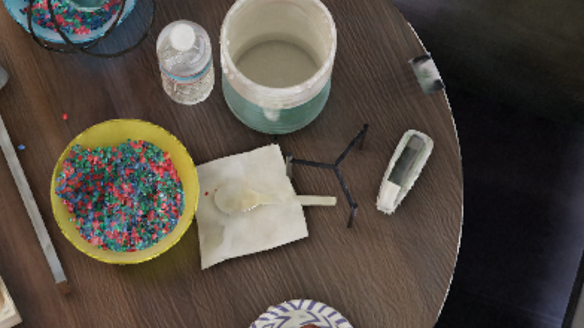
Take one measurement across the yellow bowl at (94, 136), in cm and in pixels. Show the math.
Real size ≈ 17.3 cm
Opposite edges: (124, 119), (124, 263)
Size in pixels = 263 − 119 = 144 px
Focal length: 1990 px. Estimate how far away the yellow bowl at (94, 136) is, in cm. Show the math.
Distance from the camera = focal length × real size ÷ size in pixels = 1990 × 17.3 ÷ 144 = 239.1 cm
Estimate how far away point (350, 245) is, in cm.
239.3
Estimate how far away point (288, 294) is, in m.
2.378
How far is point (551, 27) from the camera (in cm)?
317.3
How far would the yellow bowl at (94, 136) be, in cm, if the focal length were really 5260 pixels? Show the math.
Distance from the camera = focal length × real size ÷ size in pixels = 5260 × 17.3 ÷ 144 = 631.9 cm
